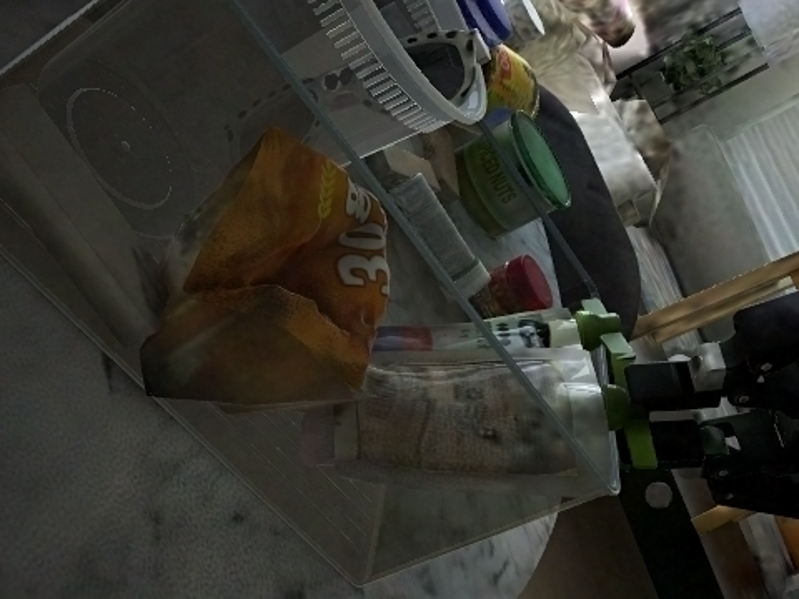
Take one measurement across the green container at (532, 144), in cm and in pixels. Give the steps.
Physical size ≈ 8.7 cm
Edges: (516, 111), (564, 207)
Apparent size = √((564 − 516)² + (207 − 111)²) = 107 px
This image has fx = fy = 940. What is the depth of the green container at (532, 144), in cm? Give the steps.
Distance from the camera = focal length × physical size / apparent size = 940 × 8.7 / 107 = 76.4 cm
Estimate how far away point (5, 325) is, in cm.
30.5
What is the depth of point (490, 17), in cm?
51.3
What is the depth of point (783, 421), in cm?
41.0
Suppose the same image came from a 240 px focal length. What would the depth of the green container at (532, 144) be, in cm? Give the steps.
Distance from the camera = focal length × physical size / apparent size = 240 × 8.7 / 107 = 19.5 cm
